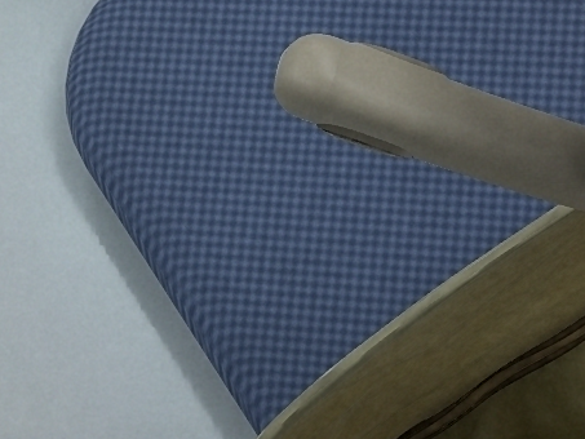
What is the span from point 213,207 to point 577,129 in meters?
0.368

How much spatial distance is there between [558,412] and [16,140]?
32.1cm

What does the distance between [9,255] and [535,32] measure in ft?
0.948

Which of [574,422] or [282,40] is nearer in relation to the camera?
[574,422]

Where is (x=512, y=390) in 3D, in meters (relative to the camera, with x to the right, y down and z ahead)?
(0.097, 0.076, 0.851)

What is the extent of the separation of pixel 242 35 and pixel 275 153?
62 millimetres

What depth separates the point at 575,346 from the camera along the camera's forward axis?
85.0 cm

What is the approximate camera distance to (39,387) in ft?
3.118

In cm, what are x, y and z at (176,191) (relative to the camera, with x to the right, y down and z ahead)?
(-5.6, -1.3, 91.0)

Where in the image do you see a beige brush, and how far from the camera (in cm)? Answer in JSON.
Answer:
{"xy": [395, 85], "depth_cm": 53.7}

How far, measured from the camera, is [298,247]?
2.926 feet

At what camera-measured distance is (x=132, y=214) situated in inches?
36.06

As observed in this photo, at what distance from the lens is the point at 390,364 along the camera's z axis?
2.517 feet

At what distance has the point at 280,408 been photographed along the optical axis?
877 mm

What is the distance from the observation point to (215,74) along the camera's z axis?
92.0 cm

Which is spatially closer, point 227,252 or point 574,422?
point 574,422

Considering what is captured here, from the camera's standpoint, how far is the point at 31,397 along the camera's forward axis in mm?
950

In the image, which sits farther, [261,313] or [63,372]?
[63,372]
